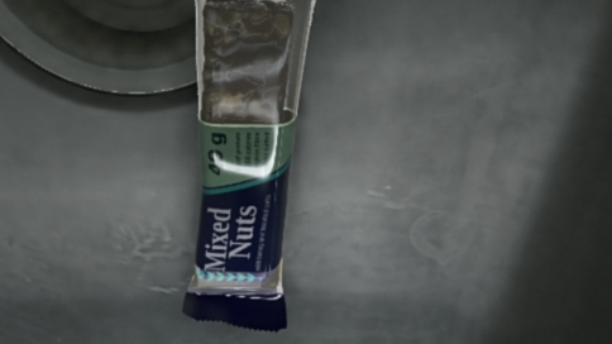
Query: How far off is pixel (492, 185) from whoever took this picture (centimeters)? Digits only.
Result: 22.8
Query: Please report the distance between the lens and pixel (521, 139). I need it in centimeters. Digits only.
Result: 21.7
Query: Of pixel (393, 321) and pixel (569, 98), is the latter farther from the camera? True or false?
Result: false
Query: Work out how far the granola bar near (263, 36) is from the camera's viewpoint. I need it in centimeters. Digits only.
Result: 17.7
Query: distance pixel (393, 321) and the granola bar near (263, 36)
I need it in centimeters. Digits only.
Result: 15.4
